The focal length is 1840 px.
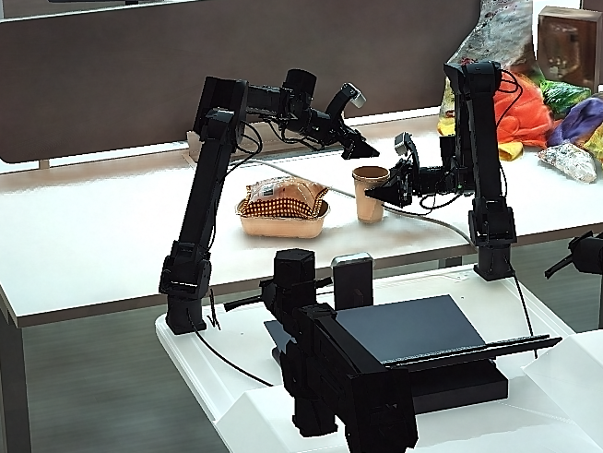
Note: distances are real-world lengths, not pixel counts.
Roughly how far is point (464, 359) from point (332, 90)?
132.7 cm

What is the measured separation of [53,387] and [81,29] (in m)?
1.125

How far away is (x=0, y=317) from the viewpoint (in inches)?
143.46

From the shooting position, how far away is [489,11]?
4.202m

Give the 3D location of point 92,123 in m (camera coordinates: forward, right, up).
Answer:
(4.023, -0.456, 0.226)

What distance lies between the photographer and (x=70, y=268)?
3.552 m

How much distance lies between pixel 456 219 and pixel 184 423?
1.076 metres

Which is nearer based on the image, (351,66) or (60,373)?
(351,66)

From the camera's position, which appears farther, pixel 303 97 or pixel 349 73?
pixel 349 73

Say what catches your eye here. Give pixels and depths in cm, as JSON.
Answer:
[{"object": "paper cup", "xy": [362, 171], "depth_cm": 374.9}, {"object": "crumpled wrapper", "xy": [579, 166], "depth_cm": 394.0}, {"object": "open container", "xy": [260, 226], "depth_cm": 366.2}]

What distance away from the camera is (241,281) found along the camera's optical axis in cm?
349.4

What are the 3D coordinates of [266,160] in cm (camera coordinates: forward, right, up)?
(406.5, -7.8, 14.7)

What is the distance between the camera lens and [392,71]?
4.226 metres

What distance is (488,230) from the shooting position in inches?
134.17

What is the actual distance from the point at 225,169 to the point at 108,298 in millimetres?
342

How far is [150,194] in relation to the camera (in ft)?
12.761

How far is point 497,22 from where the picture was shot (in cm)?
419.7

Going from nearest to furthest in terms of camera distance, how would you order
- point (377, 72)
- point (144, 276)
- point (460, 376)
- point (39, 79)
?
point (460, 376)
point (144, 276)
point (39, 79)
point (377, 72)
